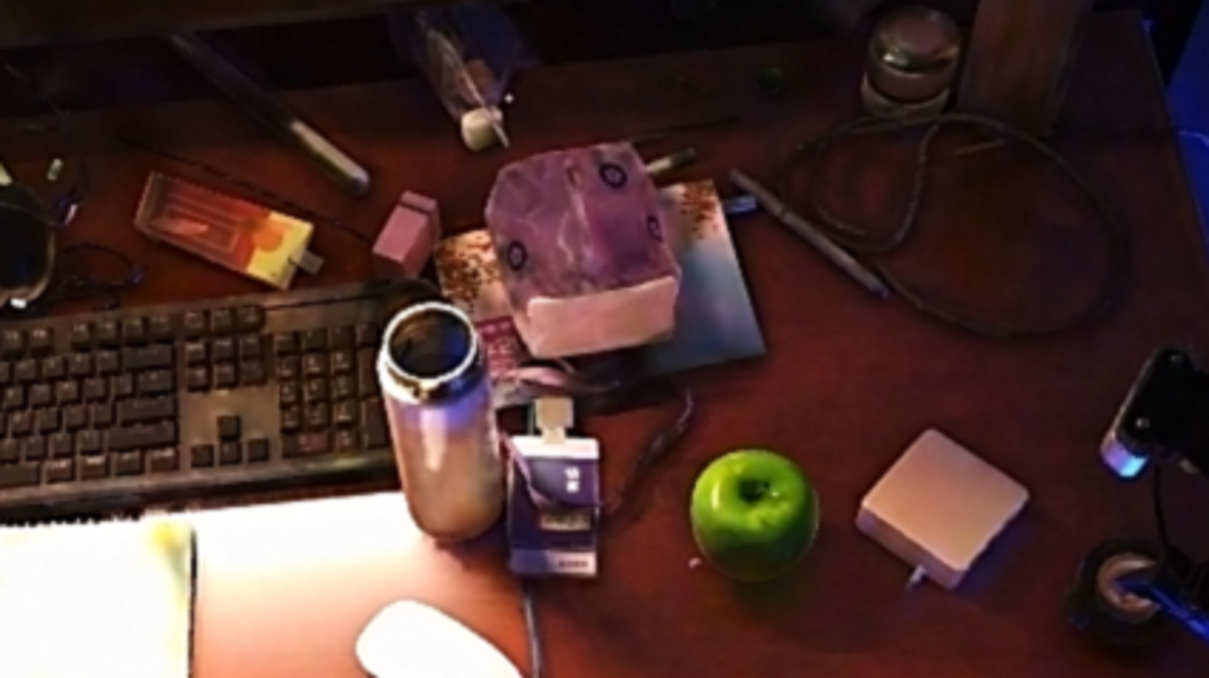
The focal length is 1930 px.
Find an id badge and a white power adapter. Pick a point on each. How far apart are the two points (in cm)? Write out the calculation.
Id badge: pixel (537, 548), depth ~ 125.7 cm
White power adapter: pixel (928, 502), depth ~ 121.8 cm
Offset in the image plane ~ 24.6 cm
Depth offset = 125.7 - 121.8 = 3.9 cm
Distance = sqrt(offset in the image plane**2 + depth offset**2) = sqrt(24.6**2 + 3.9**2) = 24.9 cm
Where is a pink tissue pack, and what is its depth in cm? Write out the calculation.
Pixel: (543, 223)
Opposite edges: (559, 151), (609, 350)
Size in the image = sqrt((609 - 559)**2 + (350 - 151)**2) = 205 px
Physical size ~ 14.0 cm
Distance from the camera = focal length * physical size / size in the image = 1930 * 14.0 / 205 = 131.8 cm
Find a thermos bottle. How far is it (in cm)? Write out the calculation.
Pixel: (454, 442)
Opposite edges: (391, 428), (495, 416)
Size in the image = sqrt((495 - 391)**2 + (428 - 416)**2) = 105 px
Physical size ~ 6.4 cm
Distance from the camera = focal length * physical size / size in the image = 1930 * 6.4 / 105 = 117.6 cm
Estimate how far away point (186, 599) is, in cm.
126.1
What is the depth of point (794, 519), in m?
1.182
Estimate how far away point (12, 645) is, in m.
1.261
